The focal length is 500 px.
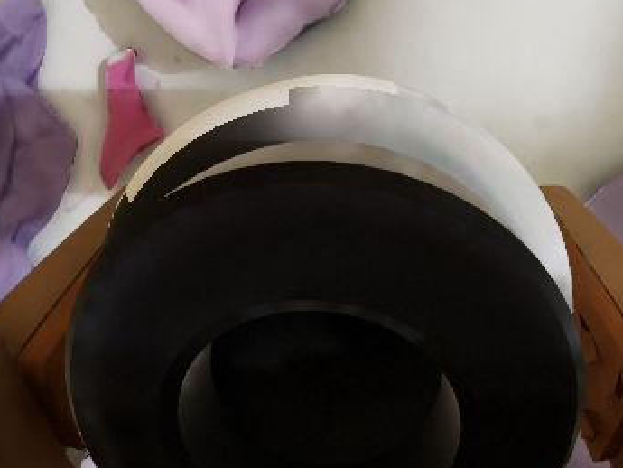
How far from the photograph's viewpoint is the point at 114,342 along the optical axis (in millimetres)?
28

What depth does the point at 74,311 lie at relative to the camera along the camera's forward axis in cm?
2.9

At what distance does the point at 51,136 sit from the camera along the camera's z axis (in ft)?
0.726

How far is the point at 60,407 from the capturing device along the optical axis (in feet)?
0.132

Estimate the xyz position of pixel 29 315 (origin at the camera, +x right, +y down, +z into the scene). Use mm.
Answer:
(-27, 9, 43)

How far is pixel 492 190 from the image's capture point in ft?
0.114

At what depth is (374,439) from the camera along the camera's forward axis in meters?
0.038

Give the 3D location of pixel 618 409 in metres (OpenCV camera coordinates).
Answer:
(0.025, 0.016, 0.035)

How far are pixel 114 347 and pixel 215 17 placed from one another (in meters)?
0.159

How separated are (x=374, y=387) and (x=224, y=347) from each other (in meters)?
0.012

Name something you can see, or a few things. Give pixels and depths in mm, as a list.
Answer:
- thread cone (320, 261): 25 mm
- purple cloth (31, 150): 223 mm
- small pink fabric scrap (127, 109): 212 mm

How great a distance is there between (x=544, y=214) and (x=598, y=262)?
0.59 inches

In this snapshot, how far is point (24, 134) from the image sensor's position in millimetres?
220

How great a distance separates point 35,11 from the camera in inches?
8.10

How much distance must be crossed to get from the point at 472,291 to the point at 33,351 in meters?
0.036
